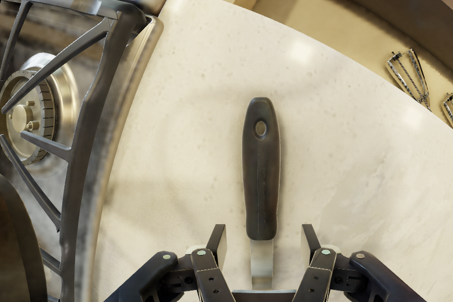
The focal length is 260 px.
How far in the gripper's pointing direction does the silver metal utensil located at (443, 105) lie beyond the fingertips in centimetres?
22.7
Determine whether the silver metal utensil located at (443, 105) is positioned to the right of the gripper in the frame. (yes/no)
Yes
What left/right and up/down correction puts the black spatula located at (264, 208) dead ahead of the jaws in centimetres? Positive means right and down.
0.0, -0.8
Report the distance the black spatula located at (264, 208) lies ahead of the fingertips along the gripper's heading. Use centimetres.
3.1
